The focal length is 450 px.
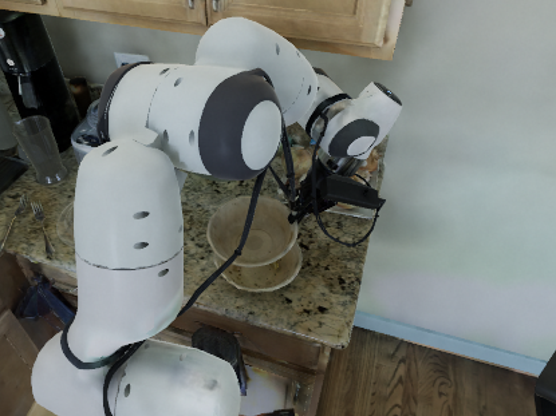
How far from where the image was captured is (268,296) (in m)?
1.05

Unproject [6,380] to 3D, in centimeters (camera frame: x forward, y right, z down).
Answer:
(129.8, -82.2, 52.1)

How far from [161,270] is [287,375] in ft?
2.75

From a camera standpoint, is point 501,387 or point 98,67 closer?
point 98,67

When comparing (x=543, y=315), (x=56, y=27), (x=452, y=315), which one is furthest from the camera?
(x=452, y=315)

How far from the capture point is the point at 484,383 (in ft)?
6.16

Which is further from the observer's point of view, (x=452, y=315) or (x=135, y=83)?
(x=452, y=315)

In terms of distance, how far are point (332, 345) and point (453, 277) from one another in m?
0.88

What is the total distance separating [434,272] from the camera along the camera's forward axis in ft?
5.58

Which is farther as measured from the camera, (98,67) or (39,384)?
(98,67)

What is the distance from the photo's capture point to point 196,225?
47.27 inches

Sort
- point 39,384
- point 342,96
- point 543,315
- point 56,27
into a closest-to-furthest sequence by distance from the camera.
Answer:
point 39,384 < point 342,96 < point 56,27 < point 543,315

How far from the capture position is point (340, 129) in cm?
75.9

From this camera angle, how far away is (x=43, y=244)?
1134 millimetres

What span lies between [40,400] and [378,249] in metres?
1.36

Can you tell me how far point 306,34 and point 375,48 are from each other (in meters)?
0.14

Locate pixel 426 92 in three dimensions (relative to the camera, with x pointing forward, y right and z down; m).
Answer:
(1.238, 0.398, -0.311)

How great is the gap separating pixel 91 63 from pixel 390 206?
44.12 inches

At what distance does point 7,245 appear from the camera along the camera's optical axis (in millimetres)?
1128

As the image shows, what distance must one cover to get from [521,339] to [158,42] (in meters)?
1.73

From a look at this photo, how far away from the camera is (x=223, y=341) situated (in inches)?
43.10

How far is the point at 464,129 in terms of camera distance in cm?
128.1

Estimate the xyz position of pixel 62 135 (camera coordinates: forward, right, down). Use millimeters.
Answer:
(1384, -690, -231)
